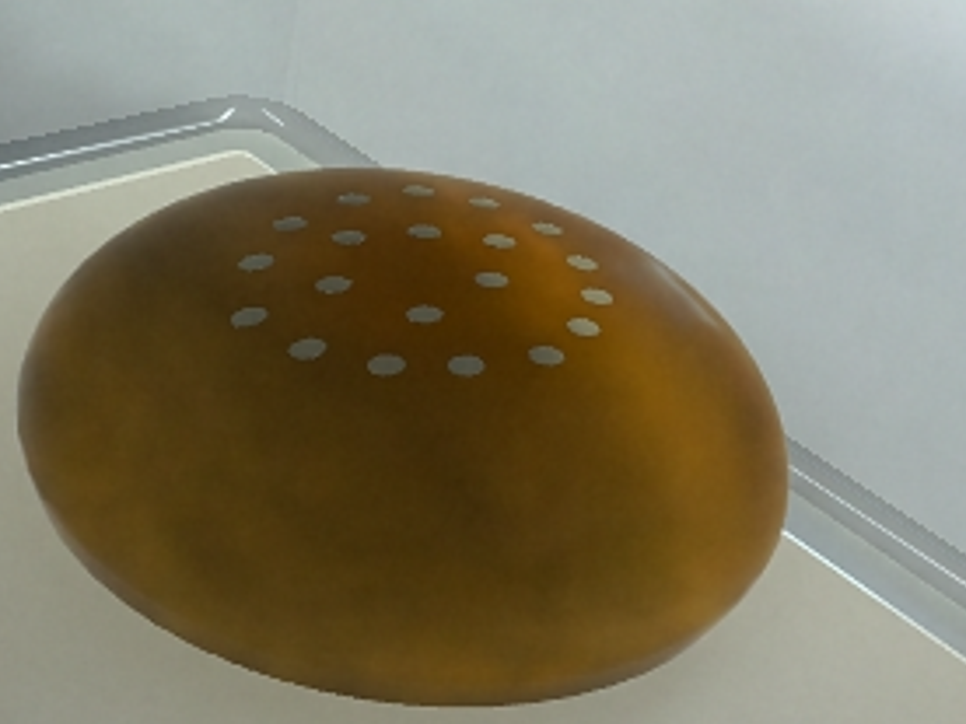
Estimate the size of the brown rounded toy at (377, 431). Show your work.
Actual size ≈ 6.9 cm
Edge pixels: (21, 360), (786, 513)
Size in the image = √((786 − 21)² + (513 − 360)²) = 780 px
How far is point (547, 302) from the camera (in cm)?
17.2
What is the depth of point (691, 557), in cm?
15.9
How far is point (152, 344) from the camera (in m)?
0.164
